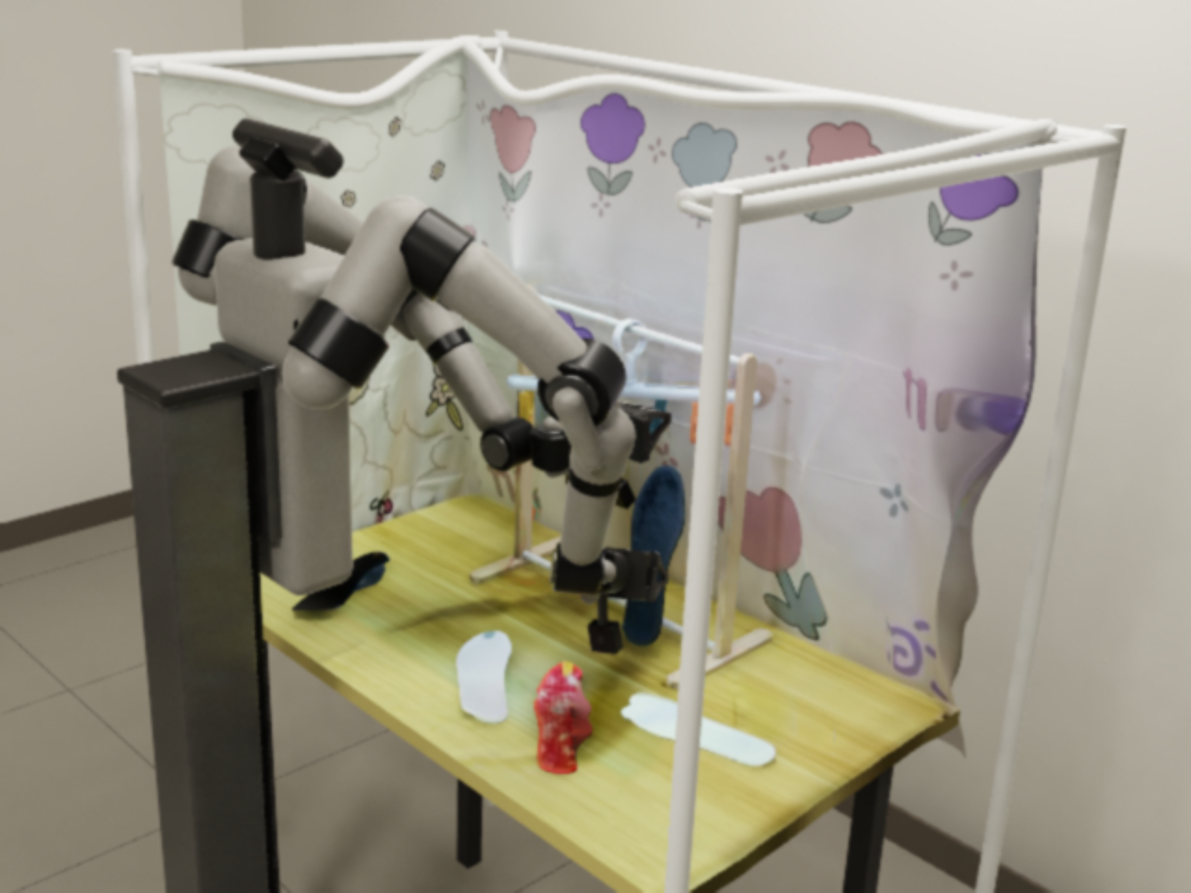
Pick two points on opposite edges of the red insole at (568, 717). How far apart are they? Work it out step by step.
True size ≈ 6.9 cm
Edge pixels: (536, 719), (587, 717)
Size in pixels = sqrt((587 - 536)^2 + (719 - 717)^2) = 51 px
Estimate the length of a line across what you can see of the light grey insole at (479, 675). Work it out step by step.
True size ≈ 6.4 cm
Edge pixels: (457, 675), (504, 677)
Size in pixels = sqrt((504 - 457)^2 + (677 - 675)^2) = 47 px
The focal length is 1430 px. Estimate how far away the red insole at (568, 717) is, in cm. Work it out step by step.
Depth = focal length * true size / size in pixels = 1430 * 6.9 / 51 = 193.5 cm
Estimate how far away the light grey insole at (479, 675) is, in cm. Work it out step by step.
Depth = focal length * true size / size in pixels = 1430 * 6.4 / 47 = 194.7 cm
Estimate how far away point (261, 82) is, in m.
1.981
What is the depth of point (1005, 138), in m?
1.612
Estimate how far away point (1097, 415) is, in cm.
234.5
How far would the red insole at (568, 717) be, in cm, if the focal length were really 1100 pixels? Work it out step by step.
Depth = focal length * true size / size in pixels = 1100 * 6.9 / 51 = 148.8 cm
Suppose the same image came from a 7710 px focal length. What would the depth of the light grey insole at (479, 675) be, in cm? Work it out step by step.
Depth = focal length * true size / size in pixels = 7710 * 6.4 / 47 = 1049.9 cm
